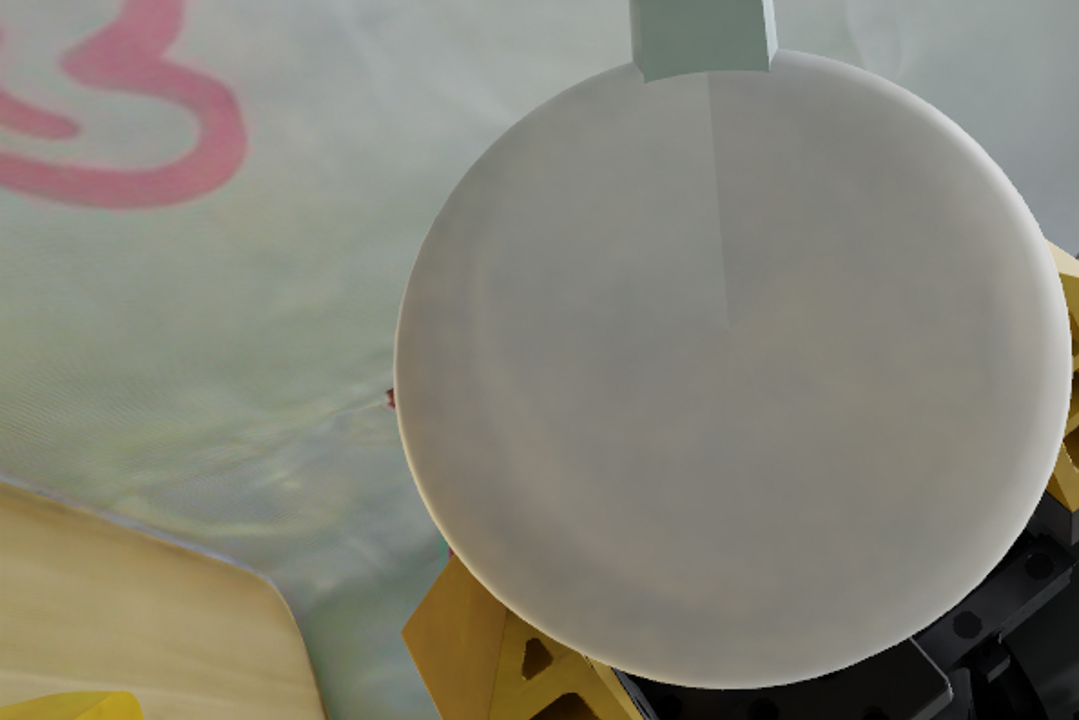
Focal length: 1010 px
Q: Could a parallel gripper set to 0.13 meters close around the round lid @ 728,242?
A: Yes
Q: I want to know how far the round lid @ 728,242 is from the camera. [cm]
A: 12.8 centimeters
